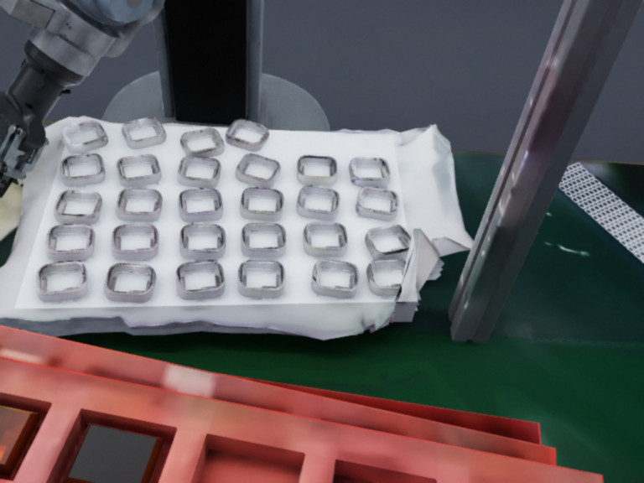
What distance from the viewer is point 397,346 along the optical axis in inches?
31.55

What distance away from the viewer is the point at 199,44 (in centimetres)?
146.8

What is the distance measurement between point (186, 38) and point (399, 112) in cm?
98.3

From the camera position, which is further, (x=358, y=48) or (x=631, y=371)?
(x=358, y=48)

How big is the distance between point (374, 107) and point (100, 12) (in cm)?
157.1

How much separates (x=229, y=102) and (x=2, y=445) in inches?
50.11

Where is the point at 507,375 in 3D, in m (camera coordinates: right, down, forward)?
(0.195, 0.140, 0.789)

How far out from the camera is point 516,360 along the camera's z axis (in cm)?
80.4

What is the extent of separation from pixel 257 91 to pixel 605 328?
96.2 cm

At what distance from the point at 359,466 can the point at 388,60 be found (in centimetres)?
222.4

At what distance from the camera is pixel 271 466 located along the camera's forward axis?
0.406 meters

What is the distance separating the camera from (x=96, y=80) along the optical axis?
2.274 m

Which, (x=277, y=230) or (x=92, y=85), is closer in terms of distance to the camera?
(x=277, y=230)

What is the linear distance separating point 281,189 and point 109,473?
0.545 metres

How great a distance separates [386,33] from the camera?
2.607m

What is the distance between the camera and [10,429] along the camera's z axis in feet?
1.295

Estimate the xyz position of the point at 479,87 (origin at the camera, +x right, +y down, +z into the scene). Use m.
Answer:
(0.509, -0.498, 2.434)

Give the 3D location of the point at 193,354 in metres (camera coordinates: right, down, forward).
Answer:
(-0.132, 0.116, 0.771)

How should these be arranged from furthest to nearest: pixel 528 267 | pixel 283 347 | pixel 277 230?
pixel 528 267
pixel 277 230
pixel 283 347

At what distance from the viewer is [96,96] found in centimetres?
222.2

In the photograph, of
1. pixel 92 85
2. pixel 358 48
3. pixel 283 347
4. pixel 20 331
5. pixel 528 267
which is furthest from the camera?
pixel 358 48

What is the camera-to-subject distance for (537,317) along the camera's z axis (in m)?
0.846

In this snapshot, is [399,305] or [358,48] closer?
[399,305]
